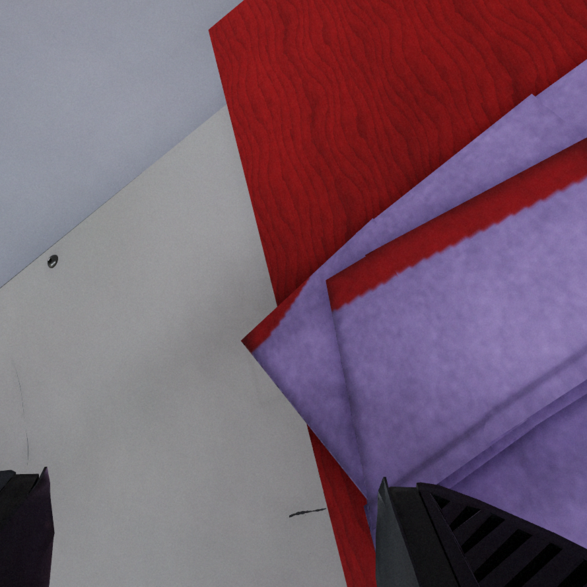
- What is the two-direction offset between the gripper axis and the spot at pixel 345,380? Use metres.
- 0.033 metres to the right and 0.013 metres down
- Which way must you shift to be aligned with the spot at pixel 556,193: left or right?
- Right
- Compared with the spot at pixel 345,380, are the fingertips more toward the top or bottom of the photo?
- Bottom
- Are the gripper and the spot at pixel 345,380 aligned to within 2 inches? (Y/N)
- Y
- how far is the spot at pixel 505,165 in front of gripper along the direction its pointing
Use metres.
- 0.118 metres
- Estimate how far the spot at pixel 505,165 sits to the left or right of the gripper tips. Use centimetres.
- 8.7 centimetres to the right
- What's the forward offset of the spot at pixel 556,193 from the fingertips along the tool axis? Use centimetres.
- 9.8 centimetres
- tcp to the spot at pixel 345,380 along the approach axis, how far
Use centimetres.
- 10.9 centimetres
